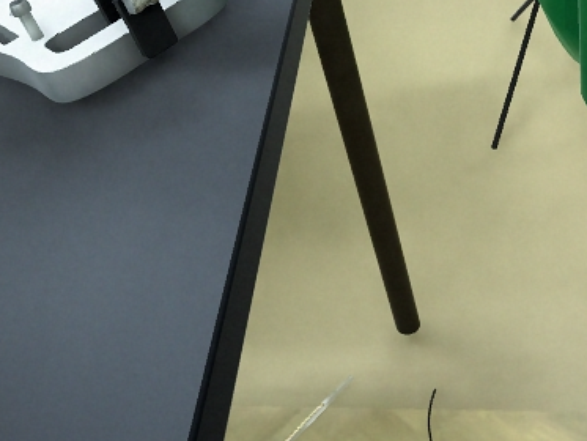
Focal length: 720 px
What is the depth value of pixel (216, 202)? Measure in cm. 31.5 cm.
What is the distance between the camera and pixel (186, 174)? Measure in cm. 33.6 cm.
What's the depth to pixel (131, 317)? Measure in cm. 27.9 cm.
Depth ordering question: pixel (81, 309) in front of pixel (235, 84) relative to the camera? Return a boolean. True
Give me the depth of pixel (18, 411). Measure in cm. 26.1 cm.
How far from the camera would you say pixel (59, 333) is? Measure in cm. 28.3 cm.
What is the distance between pixel (18, 411) and pixel (235, 84), measured point to point? Measure in cm. 19.6 cm.
